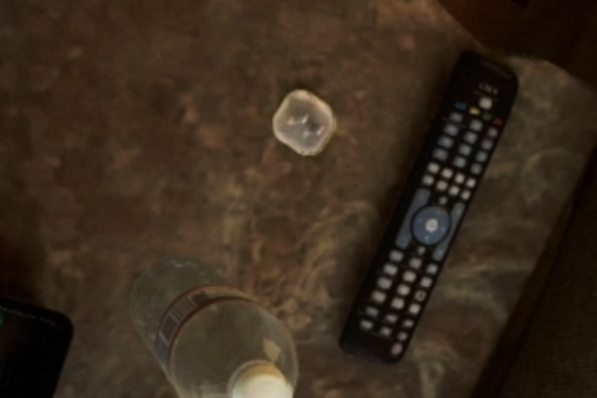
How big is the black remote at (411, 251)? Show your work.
True span ≈ 21.1 cm
Endpoints: (365, 359), (496, 57)
Span in the image = √((496 − 365)² + (359 − 57)²) = 329 px
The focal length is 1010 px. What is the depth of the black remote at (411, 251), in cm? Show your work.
Depth = focal length × true span / span in the image = 1010 × 21.1 / 329 = 64.8 cm
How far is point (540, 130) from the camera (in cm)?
69.0
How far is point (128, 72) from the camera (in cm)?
60.9
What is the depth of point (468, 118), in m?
0.645
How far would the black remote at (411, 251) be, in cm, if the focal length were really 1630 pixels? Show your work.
Depth = focal length × true span / span in the image = 1630 × 21.1 / 329 = 104.5 cm
